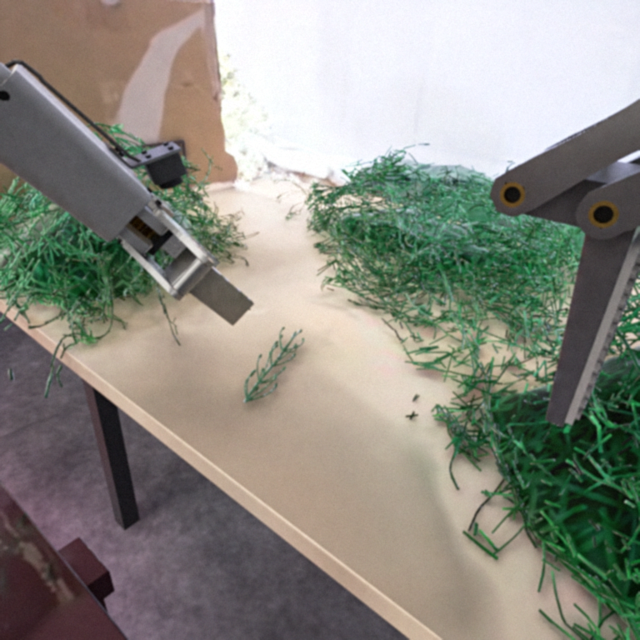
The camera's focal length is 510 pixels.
Now determine: the green plant stem at (253, 372) or the spot at pixel (301, 311), which is farther from the camera? Answer in a sentence.
Answer: Between the spot at pixel (301, 311) and the green plant stem at (253, 372), the one that lies farther from the camera is the spot at pixel (301, 311).
What is the depth value of the spot at pixel (372, 462)? Give it in cm. Answer in a sentence.
Answer: The spot at pixel (372, 462) is at a depth of 36.4cm.
Distance from camera: which is greater, the spot at pixel (632, 276) or the spot at pixel (227, 93)? Answer in a sentence.
Answer: Looking at the spot at pixel (632, 276) and the spot at pixel (227, 93), the one further back is the spot at pixel (227, 93).
Give me the depth of the spot at pixel (149, 107). Give it in cm. Answer in a sentence.
Answer: Measured from the camera, the spot at pixel (149, 107) is 79.3cm away.
How far does the spot at pixel (154, 46) lie from the point of view of this shot? Give it in cm. Answer in a sentence.
Answer: The spot at pixel (154, 46) has a depth from the camera of 76.3cm.
If I'm looking through this camera, how far away is the spot at pixel (232, 97)? Give it in cm. Answer in a sentence.
Answer: The camera's distance to the spot at pixel (232, 97) comes out to 103.3cm.
